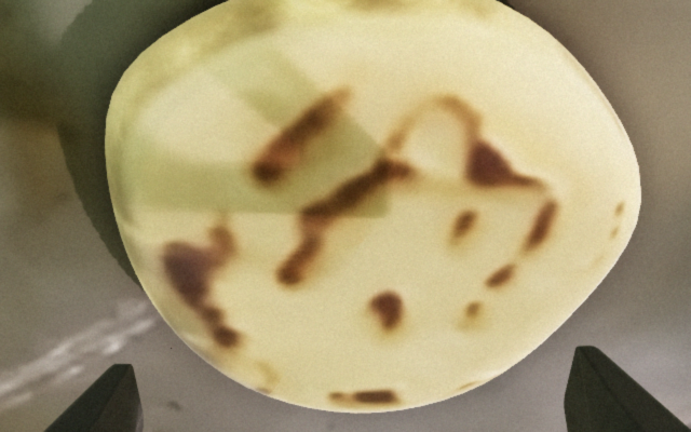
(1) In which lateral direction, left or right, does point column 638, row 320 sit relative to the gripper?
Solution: Right for point column 638, row 320.
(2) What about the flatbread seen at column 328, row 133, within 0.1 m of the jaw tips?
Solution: yes
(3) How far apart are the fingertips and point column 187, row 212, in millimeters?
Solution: Close to 49 mm.
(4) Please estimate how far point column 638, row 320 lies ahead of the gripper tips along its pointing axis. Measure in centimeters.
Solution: Close to 5.5 cm.
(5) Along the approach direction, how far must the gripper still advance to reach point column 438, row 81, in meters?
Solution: Close to 0.036 m.
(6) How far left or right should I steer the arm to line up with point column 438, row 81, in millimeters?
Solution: It's 15 mm to the right.
